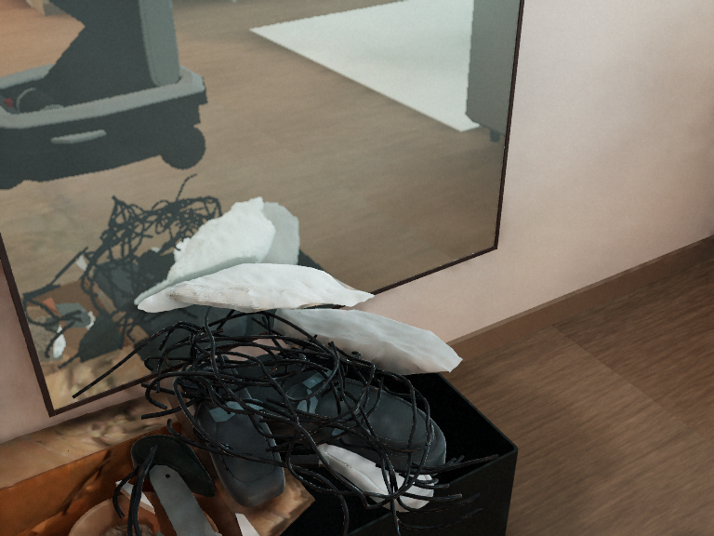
Which lies at the greater depth: pixel column 171, row 104 or pixel column 316, row 149? Tell me briefly.
That would be pixel column 316, row 149.
Based on this photo, what's the distance between the black crate at pixel column 439, row 446 and pixel column 457, row 243? Tell me briefly.
That's roughly 0.48 m.
how far away is the black crate at pixel column 439, row 446 from the camera in this shot
Tell me briefly.
Maybe 1.01 m.
I want to know how far pixel column 649, row 283 is from pixel column 197, row 240. Tell me briefly.
Approximately 1.16 m.
Check the photo: how much farther is pixel column 649, row 283 than pixel column 586, row 365? Tell me briefly.
Pixel column 649, row 283 sits 0.25 m further back.
Looking at this photo, what's the depth of pixel column 701, row 260? Tell me briefly.
1.86 m.
Order pixel column 197, row 240 and pixel column 457, row 243 by distance to the camera: which is closest? Tell me briefly.
Pretty sure it's pixel column 197, row 240.
